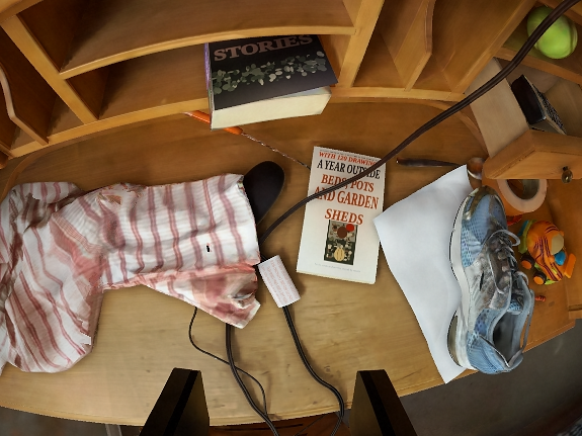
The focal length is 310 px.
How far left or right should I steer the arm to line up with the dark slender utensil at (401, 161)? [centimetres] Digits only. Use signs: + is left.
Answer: -18.2
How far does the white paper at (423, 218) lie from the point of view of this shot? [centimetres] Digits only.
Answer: 41.3
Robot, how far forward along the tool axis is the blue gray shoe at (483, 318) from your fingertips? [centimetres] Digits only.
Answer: 22.5
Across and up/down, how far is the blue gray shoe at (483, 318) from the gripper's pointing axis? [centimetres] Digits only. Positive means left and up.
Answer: -25.4, -10.5
